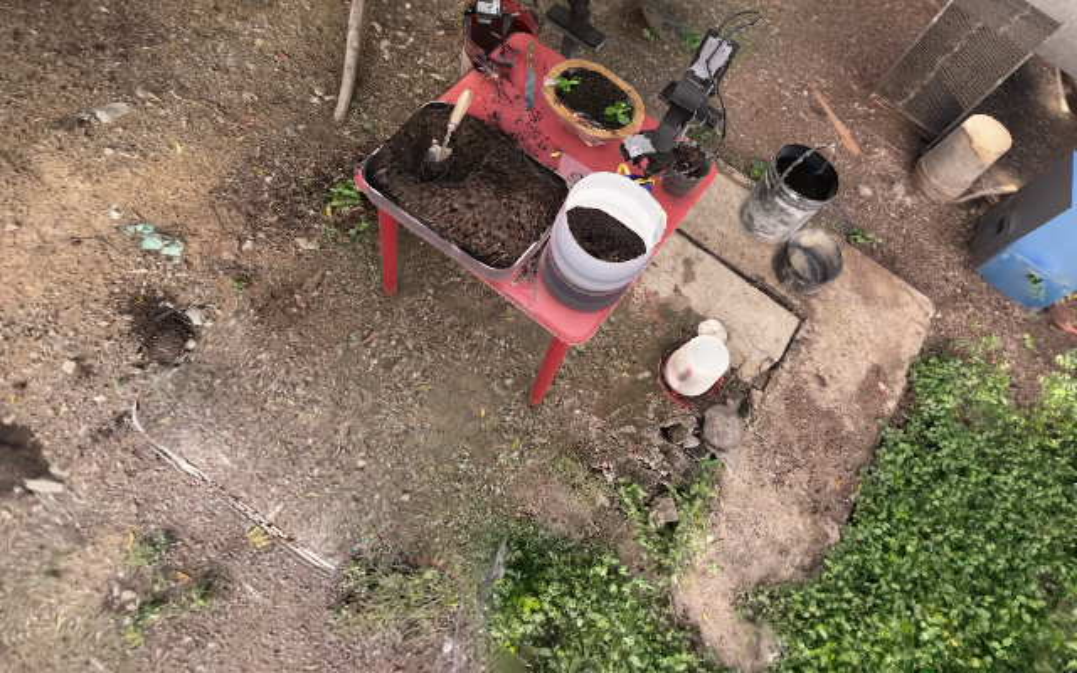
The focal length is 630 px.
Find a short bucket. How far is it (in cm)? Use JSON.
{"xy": [800, 263], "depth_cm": 272.9}
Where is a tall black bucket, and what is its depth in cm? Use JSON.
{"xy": [793, 172], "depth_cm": 256.3}
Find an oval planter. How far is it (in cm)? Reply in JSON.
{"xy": [588, 108], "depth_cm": 181.3}
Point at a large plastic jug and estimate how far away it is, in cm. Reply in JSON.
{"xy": [621, 227], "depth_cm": 162.1}
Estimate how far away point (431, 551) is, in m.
2.040
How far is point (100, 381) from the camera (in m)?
2.087
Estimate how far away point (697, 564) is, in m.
2.173
